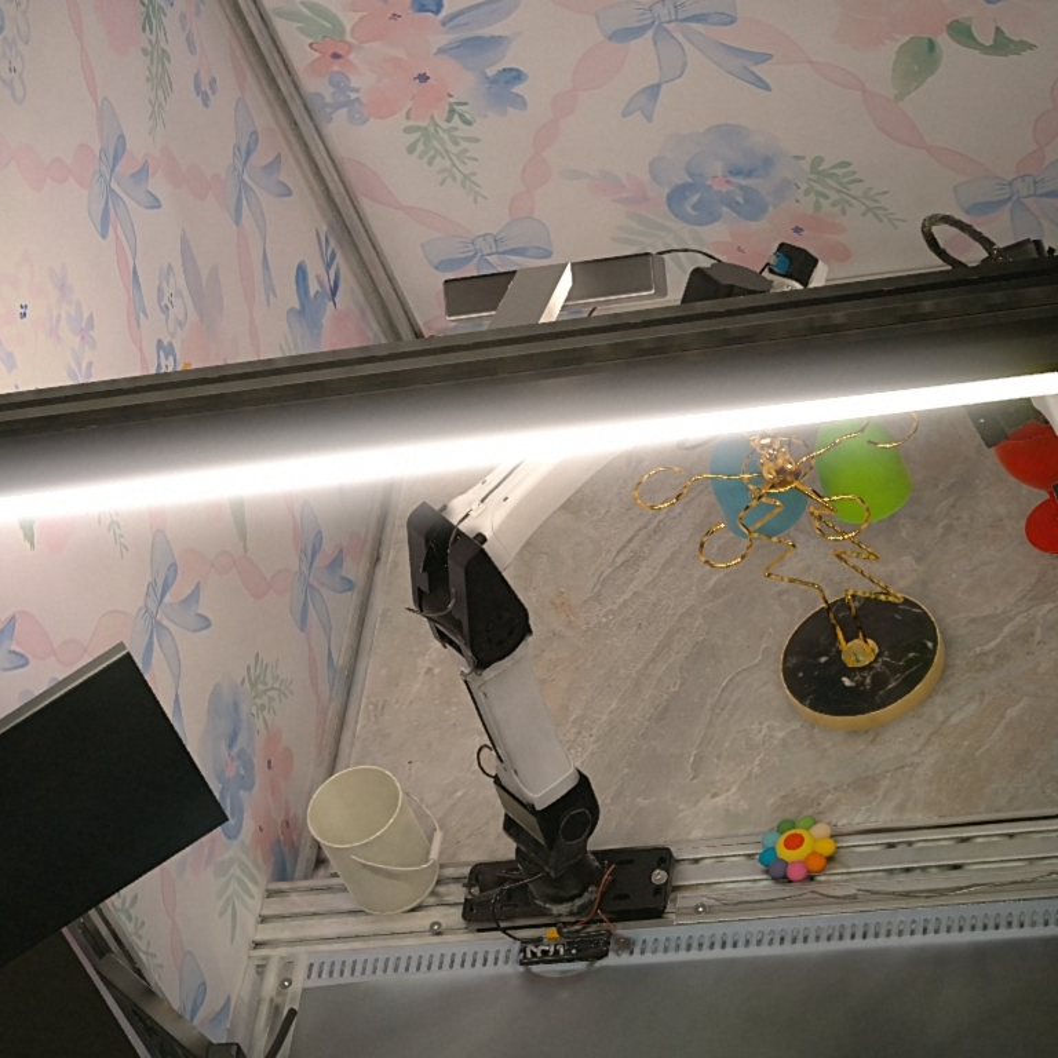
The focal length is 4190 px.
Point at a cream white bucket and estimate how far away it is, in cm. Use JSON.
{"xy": [380, 835], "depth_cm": 388.5}
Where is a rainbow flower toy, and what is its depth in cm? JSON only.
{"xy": [784, 857], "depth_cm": 382.8}
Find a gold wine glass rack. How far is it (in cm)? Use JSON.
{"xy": [857, 667], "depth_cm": 393.9}
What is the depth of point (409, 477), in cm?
434.7
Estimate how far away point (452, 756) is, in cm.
407.0
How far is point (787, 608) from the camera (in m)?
4.049
